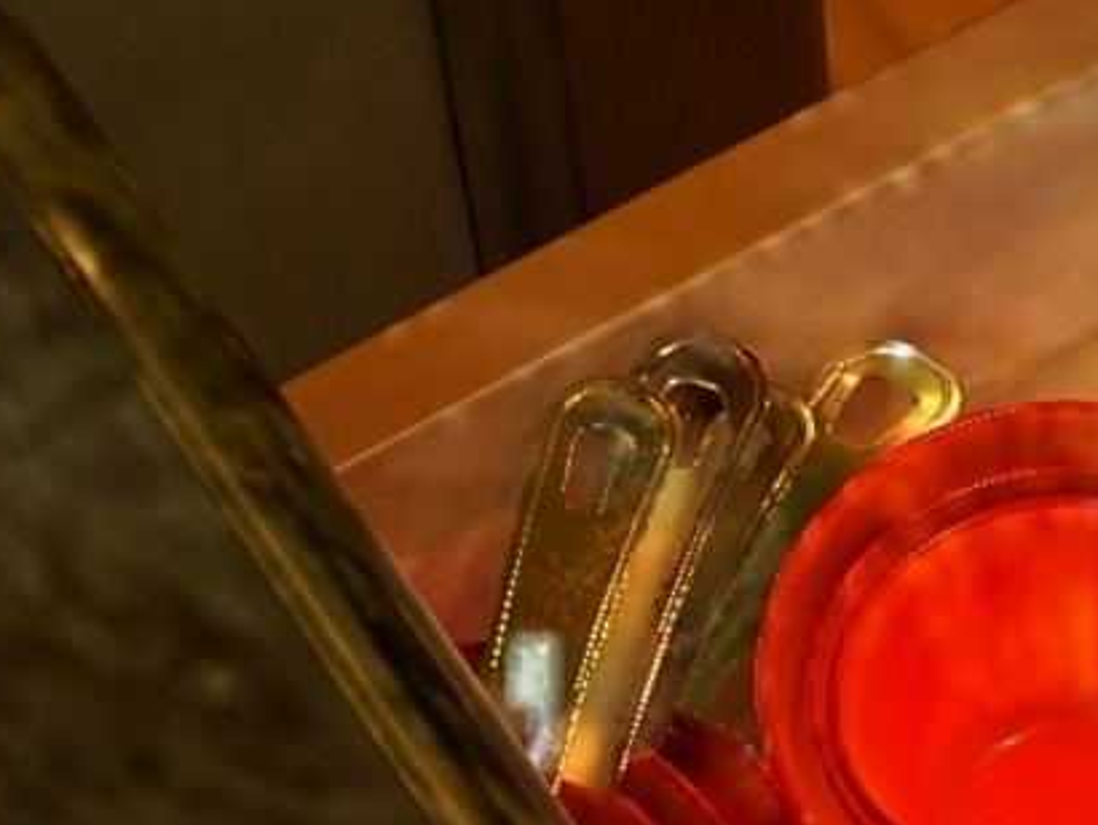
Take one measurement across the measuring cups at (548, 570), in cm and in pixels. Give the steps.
Physical size ≈ 1.7 cm
Endpoints: (506, 556), (621, 596)
Size in pixels = √((621 − 506)² + (596 − 556)²) = 122 px
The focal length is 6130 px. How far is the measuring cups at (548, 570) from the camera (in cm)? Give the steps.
Depth = focal length × physical size ÷ size in pixels = 6130 × 1.7 ÷ 122 = 85.4 cm
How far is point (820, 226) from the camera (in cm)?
86.2
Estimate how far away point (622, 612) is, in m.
0.84
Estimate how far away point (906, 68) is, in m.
0.87
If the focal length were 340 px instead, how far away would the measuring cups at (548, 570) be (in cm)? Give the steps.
Depth = focal length × physical size ÷ size in pixels = 340 × 1.7 ÷ 122 = 4.7 cm
